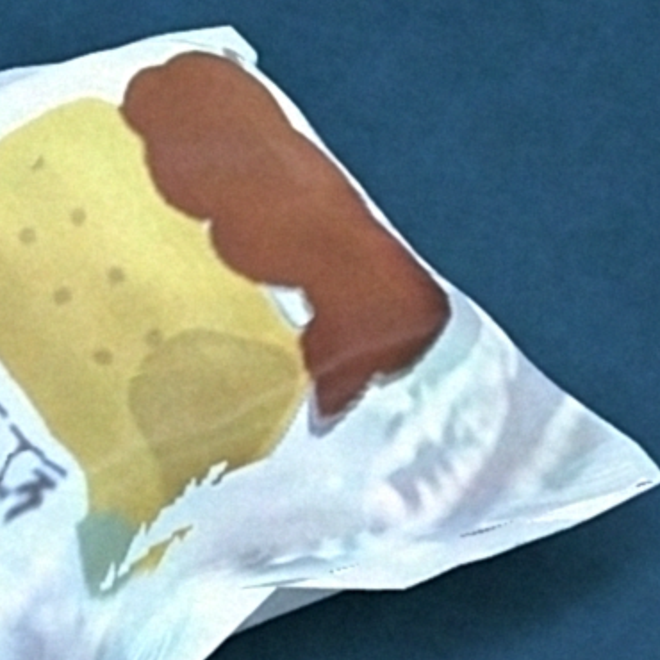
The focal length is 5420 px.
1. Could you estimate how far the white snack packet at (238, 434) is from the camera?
About 566 millimetres.
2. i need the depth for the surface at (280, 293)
About 578 millimetres.
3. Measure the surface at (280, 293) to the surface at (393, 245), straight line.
About 16 millimetres.
